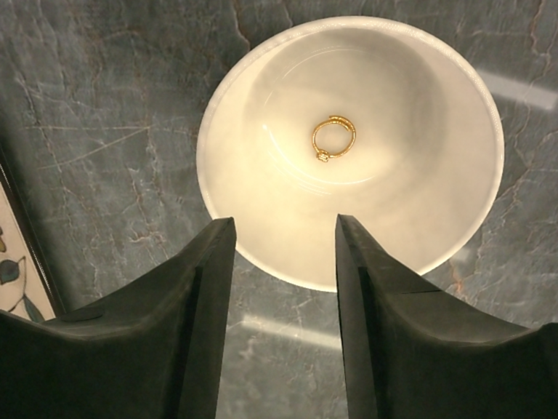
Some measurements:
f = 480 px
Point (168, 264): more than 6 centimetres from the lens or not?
Yes

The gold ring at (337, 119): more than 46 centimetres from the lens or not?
No

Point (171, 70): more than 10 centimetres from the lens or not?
Yes

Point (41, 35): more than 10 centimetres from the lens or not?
Yes

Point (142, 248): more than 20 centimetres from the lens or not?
Yes

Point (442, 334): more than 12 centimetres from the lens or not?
No

